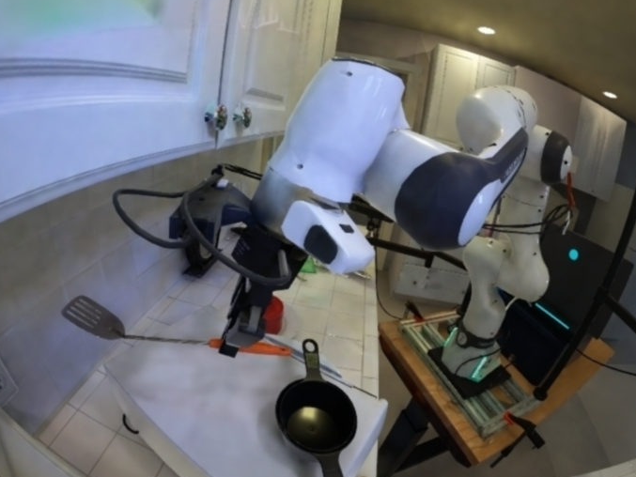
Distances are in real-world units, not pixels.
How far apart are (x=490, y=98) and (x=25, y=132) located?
50.1cm

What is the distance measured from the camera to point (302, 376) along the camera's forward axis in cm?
39.3

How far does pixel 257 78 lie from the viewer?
1.419 ft

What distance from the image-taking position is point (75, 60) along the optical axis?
12.2 cm

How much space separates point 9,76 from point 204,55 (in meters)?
0.22

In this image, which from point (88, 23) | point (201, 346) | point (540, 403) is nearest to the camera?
point (88, 23)

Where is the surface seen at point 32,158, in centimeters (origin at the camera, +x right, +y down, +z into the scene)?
(-15.8, -4.7, 11.3)

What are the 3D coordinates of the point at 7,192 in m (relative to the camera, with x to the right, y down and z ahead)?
(-0.163, -0.027, 0.099)

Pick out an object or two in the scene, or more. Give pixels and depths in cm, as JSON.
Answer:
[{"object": "slotted spatula", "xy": [112, 328], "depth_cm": 32.1}]

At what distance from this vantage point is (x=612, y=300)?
0.50m

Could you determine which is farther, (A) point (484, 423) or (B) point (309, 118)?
(A) point (484, 423)

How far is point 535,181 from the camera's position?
1.722ft

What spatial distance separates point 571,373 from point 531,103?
1.07 meters

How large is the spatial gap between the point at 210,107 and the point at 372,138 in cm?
19.5

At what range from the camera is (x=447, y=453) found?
1.26 m

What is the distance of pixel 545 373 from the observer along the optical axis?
74.5 centimetres

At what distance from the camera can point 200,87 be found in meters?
0.28

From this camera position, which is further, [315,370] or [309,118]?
[315,370]
